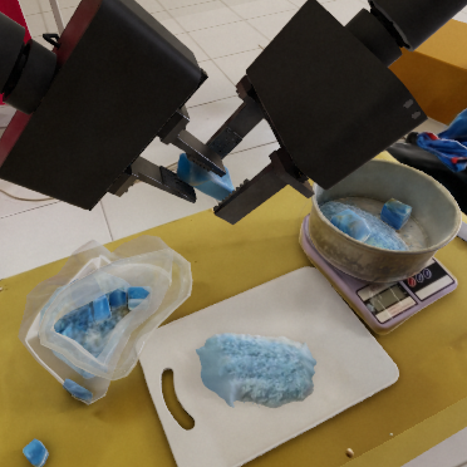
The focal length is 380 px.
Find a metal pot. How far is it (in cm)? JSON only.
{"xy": [407, 182], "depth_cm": 59.4}
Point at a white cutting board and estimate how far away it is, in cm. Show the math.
Pixel: (293, 298)
Opposite edges: (159, 417), (357, 317)
Span in pixels = sqrt((357 - 159)^2 + (417 - 317)^2) = 222 px
Real span: about 30.1 cm
Depth = focal length * real span / span in pixels = 380 * 30.1 / 222 = 51.5 cm
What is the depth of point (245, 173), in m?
1.124
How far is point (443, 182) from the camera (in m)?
0.906
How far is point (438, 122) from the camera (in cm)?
122.8
